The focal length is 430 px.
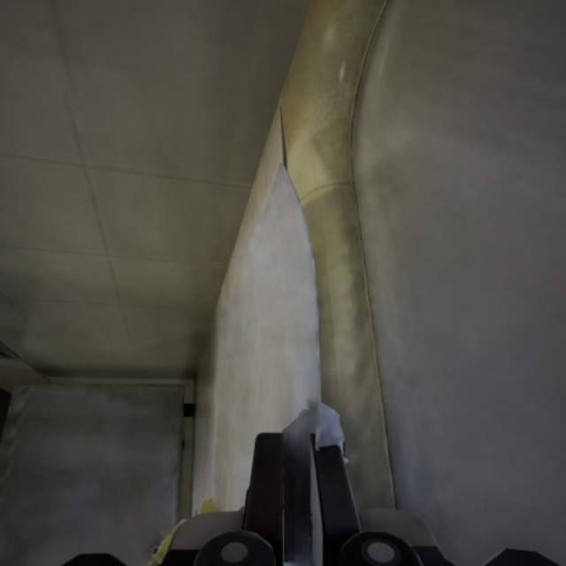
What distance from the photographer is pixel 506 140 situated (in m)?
0.147

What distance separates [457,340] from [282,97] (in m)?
0.129

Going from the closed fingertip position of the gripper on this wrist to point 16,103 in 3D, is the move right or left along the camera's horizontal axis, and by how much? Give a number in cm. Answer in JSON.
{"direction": "left", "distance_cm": 12.6}

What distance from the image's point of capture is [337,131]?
6.32 inches

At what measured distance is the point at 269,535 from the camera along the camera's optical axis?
0.232 feet

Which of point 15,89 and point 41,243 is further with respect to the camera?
point 41,243

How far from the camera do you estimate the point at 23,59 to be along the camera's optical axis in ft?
0.577

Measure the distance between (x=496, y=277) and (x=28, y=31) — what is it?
0.636 feet

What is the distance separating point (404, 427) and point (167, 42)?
166mm

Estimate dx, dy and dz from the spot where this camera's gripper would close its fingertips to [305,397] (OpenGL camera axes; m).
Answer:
(0.002, 0.019, 0.002)

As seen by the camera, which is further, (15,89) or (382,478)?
(15,89)

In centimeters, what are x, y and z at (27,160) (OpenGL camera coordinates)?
(-13.8, 6.6, -23.2)

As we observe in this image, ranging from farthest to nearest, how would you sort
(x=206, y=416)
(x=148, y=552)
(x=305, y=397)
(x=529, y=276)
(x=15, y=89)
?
(x=148, y=552), (x=206, y=416), (x=15, y=89), (x=529, y=276), (x=305, y=397)

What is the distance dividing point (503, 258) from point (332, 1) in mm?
104

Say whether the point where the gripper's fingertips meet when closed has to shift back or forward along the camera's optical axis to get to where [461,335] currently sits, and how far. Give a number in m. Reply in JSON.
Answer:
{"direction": "forward", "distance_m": 0.020}

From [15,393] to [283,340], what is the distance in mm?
655

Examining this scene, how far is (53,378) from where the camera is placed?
751mm

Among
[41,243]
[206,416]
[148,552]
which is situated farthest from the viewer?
[148,552]

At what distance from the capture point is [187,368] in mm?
703

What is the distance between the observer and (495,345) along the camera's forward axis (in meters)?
0.129

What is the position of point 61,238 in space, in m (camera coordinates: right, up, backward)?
(-0.160, 0.032, -0.309)

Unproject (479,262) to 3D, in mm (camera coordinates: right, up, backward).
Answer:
(64, 7, -140)

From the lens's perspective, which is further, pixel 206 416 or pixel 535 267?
pixel 206 416

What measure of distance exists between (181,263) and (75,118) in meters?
0.157

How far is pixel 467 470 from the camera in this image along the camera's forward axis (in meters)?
0.113

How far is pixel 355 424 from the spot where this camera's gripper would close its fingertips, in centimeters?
2.4

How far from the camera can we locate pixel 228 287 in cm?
34.6
